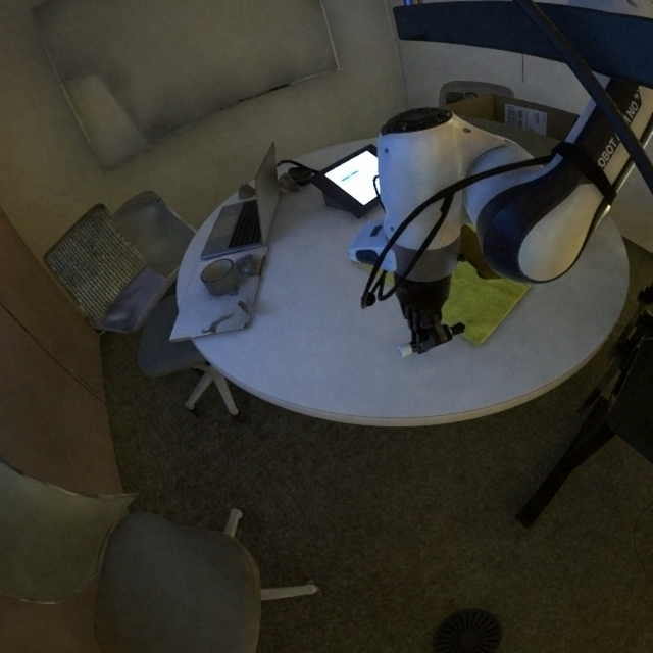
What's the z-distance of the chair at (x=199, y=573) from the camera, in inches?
It's roughly 22.1 inches from the lens.
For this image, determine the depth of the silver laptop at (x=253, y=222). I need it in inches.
The camera is 38.5 inches from the silver laptop at (x=253, y=222).
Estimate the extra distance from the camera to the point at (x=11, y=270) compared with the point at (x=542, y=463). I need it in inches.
Close to 7.8 inches.
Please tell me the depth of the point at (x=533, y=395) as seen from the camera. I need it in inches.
Roughly 18.3 inches from the viewpoint.
